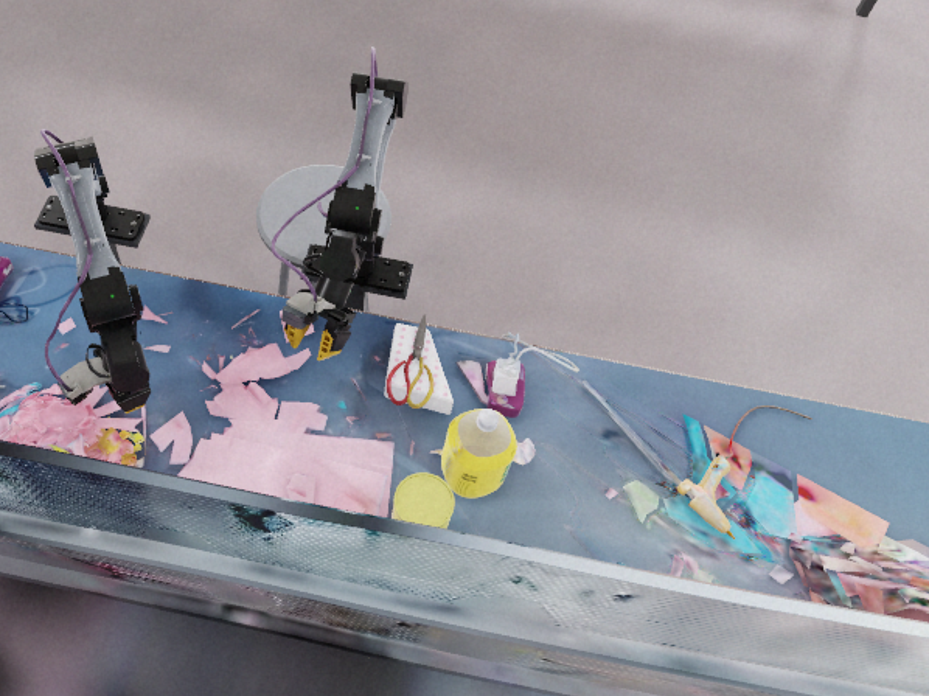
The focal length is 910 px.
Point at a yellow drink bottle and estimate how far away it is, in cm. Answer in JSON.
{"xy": [485, 455], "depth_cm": 142.4}
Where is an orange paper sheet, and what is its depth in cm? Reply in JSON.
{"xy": [866, 524], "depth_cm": 155.6}
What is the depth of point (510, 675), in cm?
136.5
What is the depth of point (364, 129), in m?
1.498
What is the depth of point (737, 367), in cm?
260.2
